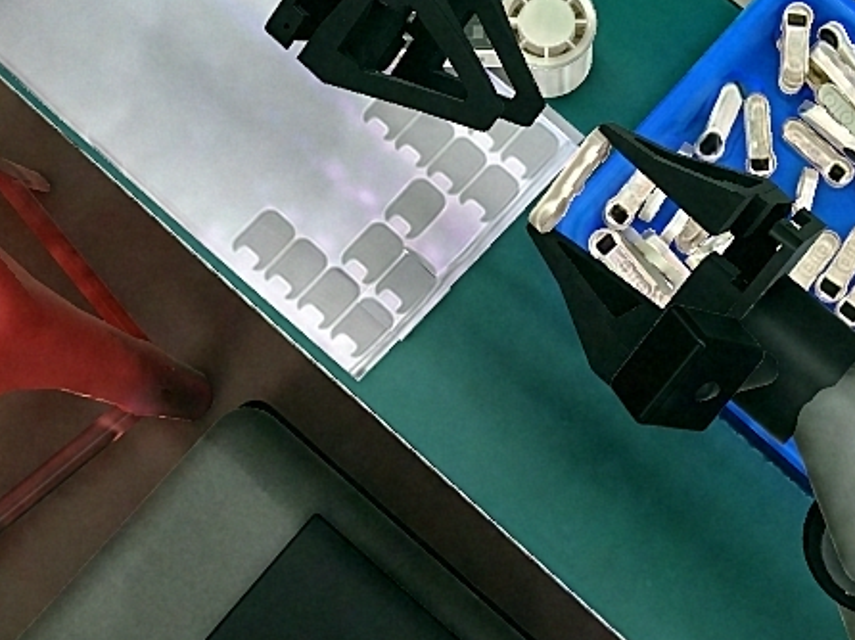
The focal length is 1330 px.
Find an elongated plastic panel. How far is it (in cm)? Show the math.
Pixel: (595, 144)
Edges: (536, 227), (603, 138)
Size in the image = sqrt((603 - 536)^2 + (227 - 138)^2) = 111 px
True size: about 5.1 cm
Depth = focal length * true size / size in the image = 1330 * 5.1 / 111 = 61.1 cm
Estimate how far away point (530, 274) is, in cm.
80.6
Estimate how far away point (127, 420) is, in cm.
132.8
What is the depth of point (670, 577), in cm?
75.7
